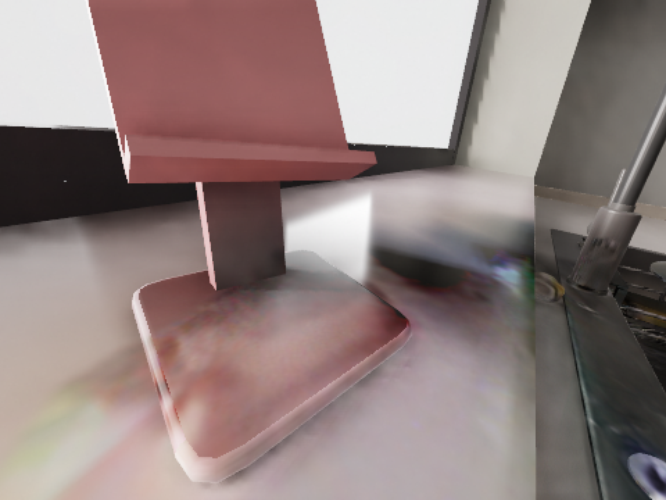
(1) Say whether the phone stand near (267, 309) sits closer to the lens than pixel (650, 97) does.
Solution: yes
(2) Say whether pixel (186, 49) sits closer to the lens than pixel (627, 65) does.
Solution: yes
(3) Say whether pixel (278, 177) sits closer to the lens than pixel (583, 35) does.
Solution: yes
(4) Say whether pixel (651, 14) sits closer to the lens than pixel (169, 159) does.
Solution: no
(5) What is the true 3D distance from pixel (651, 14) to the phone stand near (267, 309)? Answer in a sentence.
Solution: The direct distance between pixel (651, 14) and the phone stand near (267, 309) works out to 1.547m.
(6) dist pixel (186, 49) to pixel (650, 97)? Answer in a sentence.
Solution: In the real scene, pixel (186, 49) and pixel (650, 97) are separated by 1.496m, point to point.
